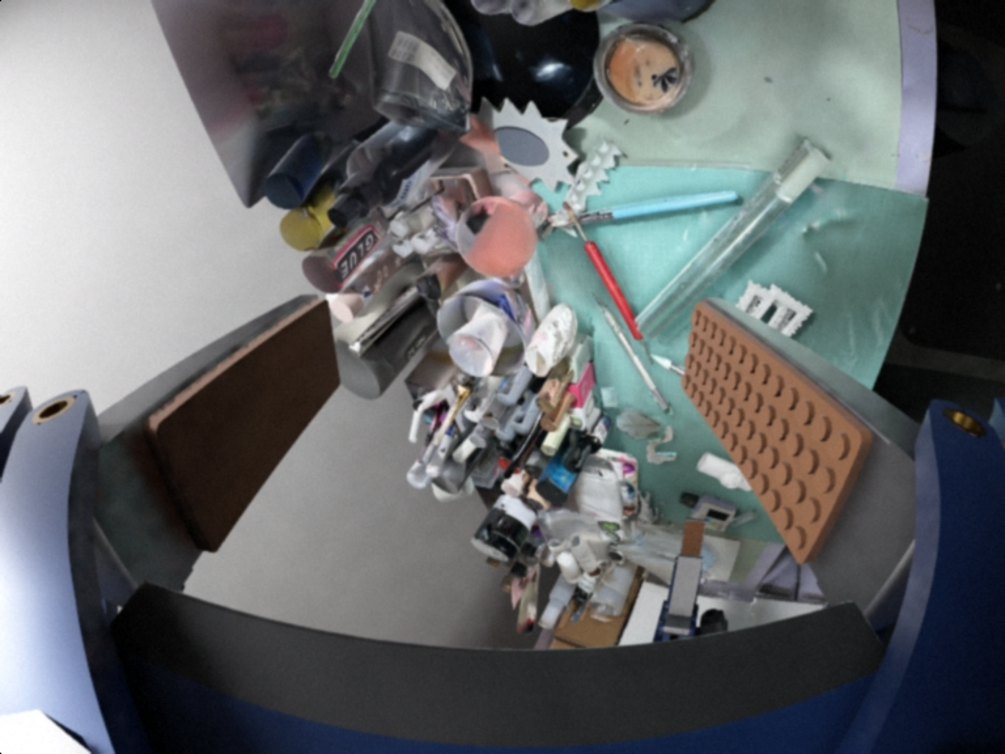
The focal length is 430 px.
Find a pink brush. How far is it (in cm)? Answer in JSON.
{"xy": [493, 242], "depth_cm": 24.1}
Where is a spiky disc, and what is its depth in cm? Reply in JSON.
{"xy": [525, 140], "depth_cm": 26.7}
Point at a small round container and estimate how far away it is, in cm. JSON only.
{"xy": [665, 59], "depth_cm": 16.7}
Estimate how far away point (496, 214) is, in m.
0.236
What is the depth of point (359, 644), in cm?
1.8
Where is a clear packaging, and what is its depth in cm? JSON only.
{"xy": [422, 63], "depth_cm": 21.5}
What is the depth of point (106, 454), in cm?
3.1
